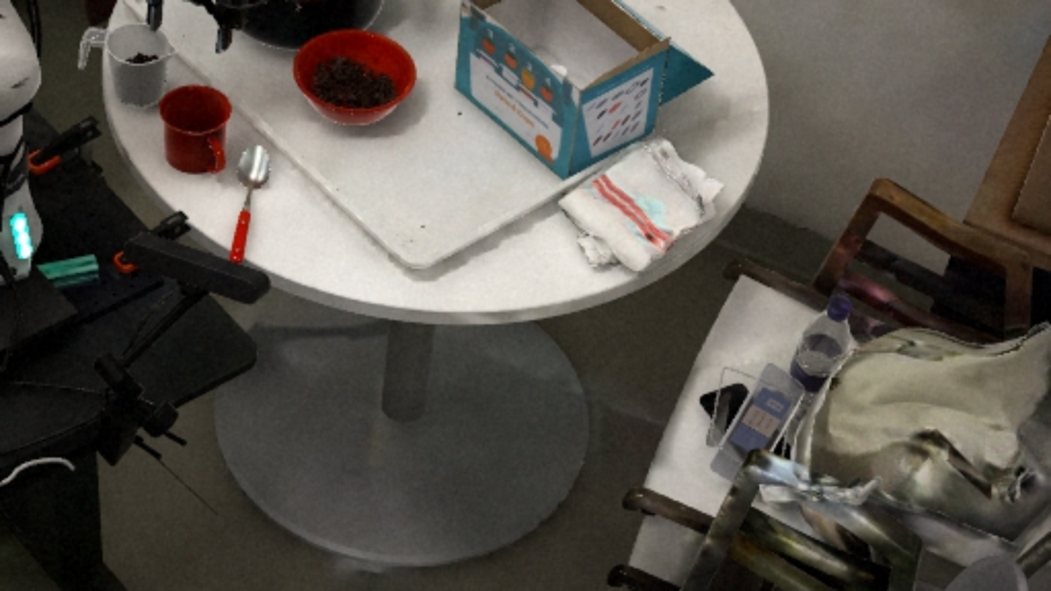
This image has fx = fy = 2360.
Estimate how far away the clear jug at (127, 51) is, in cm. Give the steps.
Real size ~ 9.9 cm
Edge pixels: (113, 93), (137, 22)
Apparent size = sqrt((137 - 113)**2 + (93 - 22)**2) = 75 px
Distance = focal length * real size / apparent size = 2360 * 9.9 / 75 = 311.5 cm
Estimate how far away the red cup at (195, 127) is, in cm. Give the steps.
Real size ~ 11.6 cm
Edge pixels: (195, 84), (195, 174)
Apparent size = 174 - 84 = 90 px
Distance = focal length * real size / apparent size = 2360 * 11.6 / 90 = 304.2 cm
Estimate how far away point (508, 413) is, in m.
3.775
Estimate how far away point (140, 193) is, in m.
4.057
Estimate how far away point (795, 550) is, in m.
2.824
